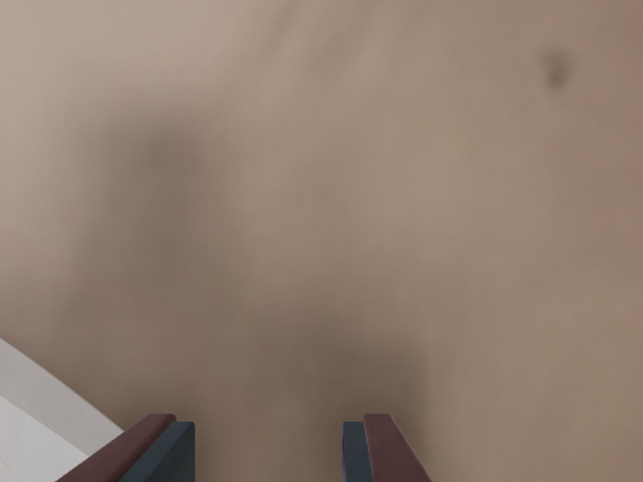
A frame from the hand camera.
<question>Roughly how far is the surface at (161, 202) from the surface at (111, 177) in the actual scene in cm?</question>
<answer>1.1cm.</answer>
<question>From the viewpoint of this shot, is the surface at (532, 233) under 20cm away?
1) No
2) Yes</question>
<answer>2</answer>
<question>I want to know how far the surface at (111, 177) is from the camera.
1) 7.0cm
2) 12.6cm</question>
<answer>2</answer>
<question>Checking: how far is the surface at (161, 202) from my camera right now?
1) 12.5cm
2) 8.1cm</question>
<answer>1</answer>
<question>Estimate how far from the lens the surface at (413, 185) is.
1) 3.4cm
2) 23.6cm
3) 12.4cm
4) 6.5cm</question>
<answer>3</answer>
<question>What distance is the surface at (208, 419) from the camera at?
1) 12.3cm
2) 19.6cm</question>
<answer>1</answer>
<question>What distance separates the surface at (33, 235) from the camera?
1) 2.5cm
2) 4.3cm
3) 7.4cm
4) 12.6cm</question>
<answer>4</answer>
